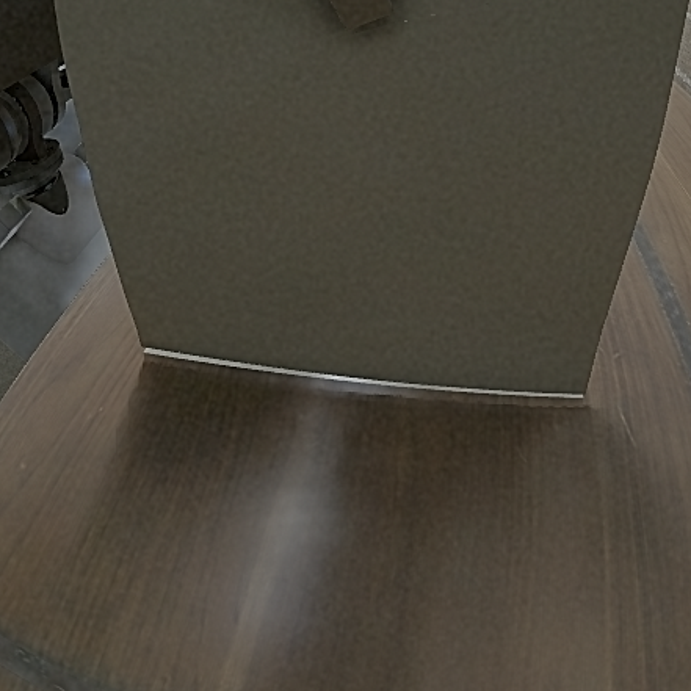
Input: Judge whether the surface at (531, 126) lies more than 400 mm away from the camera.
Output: No
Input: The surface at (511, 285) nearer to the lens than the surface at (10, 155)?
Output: Yes
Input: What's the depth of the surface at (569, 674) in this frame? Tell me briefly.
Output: It's about 187 mm away.
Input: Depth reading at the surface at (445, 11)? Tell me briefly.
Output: It's roughly 161 mm from the lens.
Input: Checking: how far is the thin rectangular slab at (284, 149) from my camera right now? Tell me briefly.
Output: 218 mm or so.
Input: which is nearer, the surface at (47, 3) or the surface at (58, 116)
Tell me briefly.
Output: The surface at (47, 3), by the look of it.
